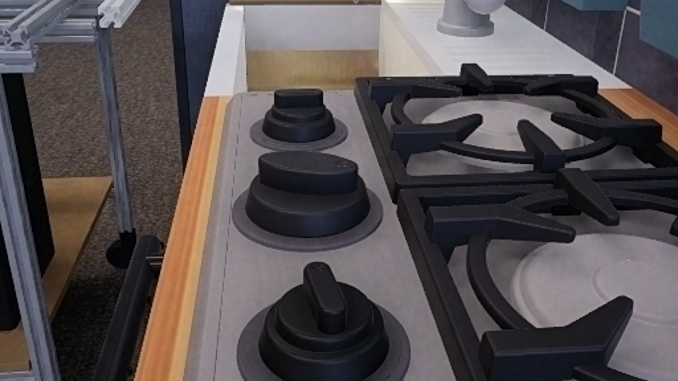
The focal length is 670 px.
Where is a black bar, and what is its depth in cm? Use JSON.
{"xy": [138, 291], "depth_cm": 31.9}
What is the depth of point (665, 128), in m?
0.378
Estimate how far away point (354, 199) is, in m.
0.244
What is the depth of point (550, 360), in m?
0.162
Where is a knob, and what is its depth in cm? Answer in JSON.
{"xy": [327, 314], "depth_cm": 16.9}
